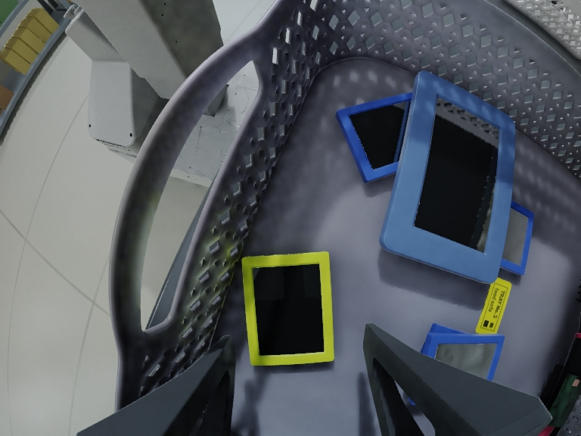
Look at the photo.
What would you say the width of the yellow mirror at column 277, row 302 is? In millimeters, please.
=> 40 mm.
